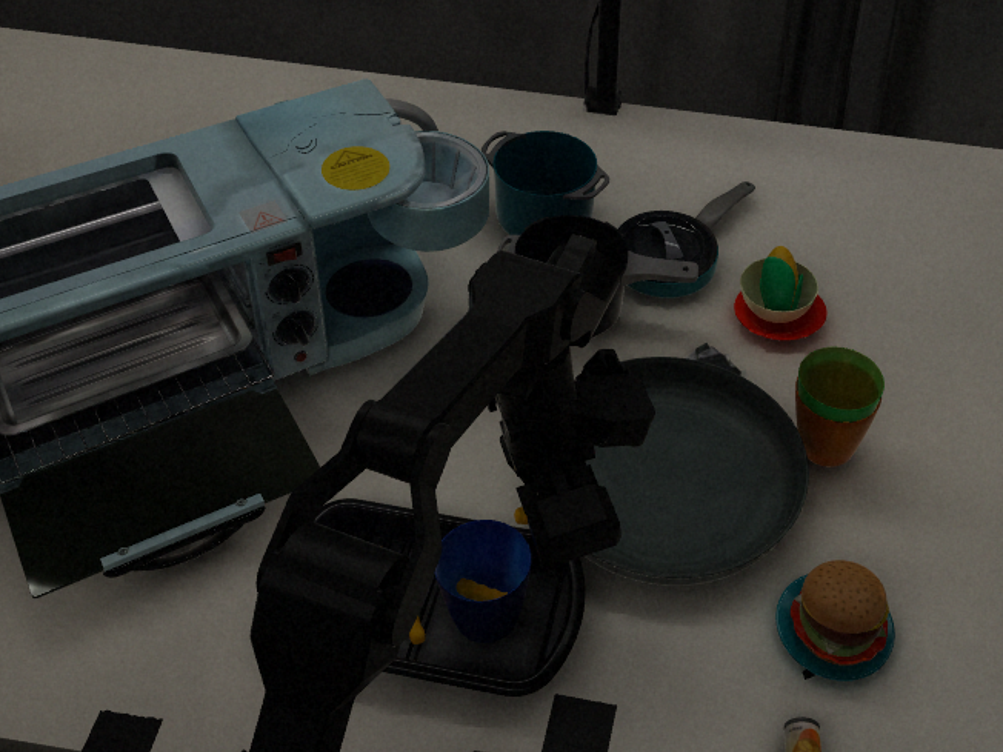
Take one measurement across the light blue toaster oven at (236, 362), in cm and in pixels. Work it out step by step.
Actual span ≈ 35.2 cm
Endpoints: (169, 136), (277, 498)
Span in the image = √((277 - 169)² + (498 - 136)²) = 378 px
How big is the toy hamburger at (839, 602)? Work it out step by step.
Actual span ≈ 8.2 cm
Endpoints: (839, 560), (839, 665)
Span in the image = 665 - 560 = 105 px
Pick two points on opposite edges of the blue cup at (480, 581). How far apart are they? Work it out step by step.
Actual span ≈ 9.6 cm
Endpoints: (467, 637), (495, 520)
Span in the image = √((495 - 467)² + (637 - 520)²) = 120 px
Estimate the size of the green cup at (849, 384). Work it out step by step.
Actual span ≈ 7.8 cm
Endpoints: (798, 384), (884, 384)
Span in the image = 884 - 798 = 86 px
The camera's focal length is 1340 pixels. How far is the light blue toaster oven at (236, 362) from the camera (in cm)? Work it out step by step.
Distance from the camera = focal length × actual span / span in the image = 1340 × 35.2 / 378 = 124.8 cm
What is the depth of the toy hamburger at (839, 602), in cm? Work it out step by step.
Distance from the camera = focal length × actual span / span in the image = 1340 × 8.2 / 105 = 104.6 cm
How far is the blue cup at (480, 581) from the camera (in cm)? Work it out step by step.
Distance from the camera = focal length × actual span / span in the image = 1340 × 9.6 / 120 = 107.2 cm
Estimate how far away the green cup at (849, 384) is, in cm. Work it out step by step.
Distance from the camera = focal length × actual span / span in the image = 1340 × 7.8 / 86 = 121.5 cm
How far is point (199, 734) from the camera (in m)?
1.028
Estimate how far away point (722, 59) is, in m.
2.081
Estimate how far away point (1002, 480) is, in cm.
125.3
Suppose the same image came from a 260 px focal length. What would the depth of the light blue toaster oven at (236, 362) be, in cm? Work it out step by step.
Distance from the camera = focal length × actual span / span in the image = 260 × 35.2 / 378 = 24.2 cm
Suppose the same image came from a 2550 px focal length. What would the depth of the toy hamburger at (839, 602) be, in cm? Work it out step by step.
Distance from the camera = focal length × actual span / span in the image = 2550 × 8.2 / 105 = 199.1 cm
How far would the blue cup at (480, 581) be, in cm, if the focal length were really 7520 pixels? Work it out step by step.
Distance from the camera = focal length × actual span / span in the image = 7520 × 9.6 / 120 = 601.6 cm
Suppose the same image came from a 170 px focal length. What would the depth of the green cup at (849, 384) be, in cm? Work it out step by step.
Distance from the camera = focal length × actual span / span in the image = 170 × 7.8 / 86 = 15.4 cm
